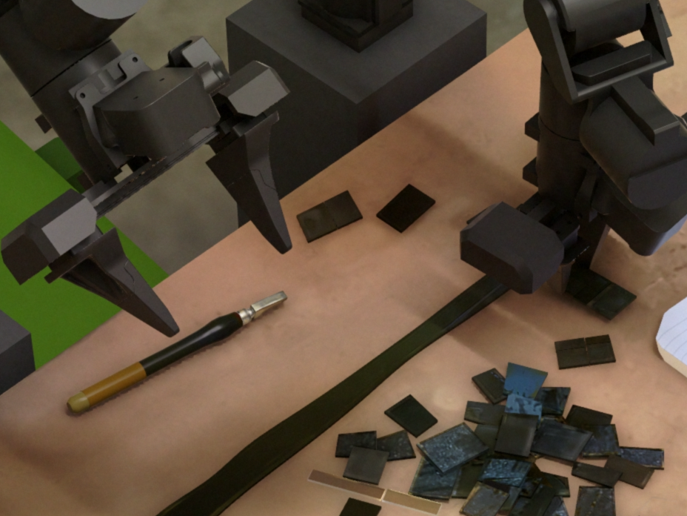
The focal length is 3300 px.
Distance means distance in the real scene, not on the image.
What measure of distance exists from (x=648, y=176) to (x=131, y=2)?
43.8 cm

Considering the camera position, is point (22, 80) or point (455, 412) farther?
point (455, 412)

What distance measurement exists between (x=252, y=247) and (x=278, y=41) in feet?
0.727

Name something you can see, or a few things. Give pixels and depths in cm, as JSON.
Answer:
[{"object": "long dark strip", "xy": [286, 437], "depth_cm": 219.2}]

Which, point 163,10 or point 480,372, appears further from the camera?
point 163,10

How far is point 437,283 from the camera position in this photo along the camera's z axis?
2.293 m

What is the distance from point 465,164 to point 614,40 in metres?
0.259

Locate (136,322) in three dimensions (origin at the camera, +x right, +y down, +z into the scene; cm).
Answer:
(-14.3, 4.5, 227.3)

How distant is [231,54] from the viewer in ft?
8.270

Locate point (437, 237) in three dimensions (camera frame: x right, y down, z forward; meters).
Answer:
(0.066, -0.014, 2.325)

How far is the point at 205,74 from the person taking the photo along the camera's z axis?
1818mm

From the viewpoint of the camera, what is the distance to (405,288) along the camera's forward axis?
2291 millimetres

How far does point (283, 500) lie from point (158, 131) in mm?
429

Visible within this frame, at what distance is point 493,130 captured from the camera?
2.401 metres

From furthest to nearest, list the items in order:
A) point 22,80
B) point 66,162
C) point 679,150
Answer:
point 66,162 → point 679,150 → point 22,80

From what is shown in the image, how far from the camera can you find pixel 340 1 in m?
2.452

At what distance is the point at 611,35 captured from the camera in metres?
2.097

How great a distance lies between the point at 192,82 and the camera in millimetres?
1808
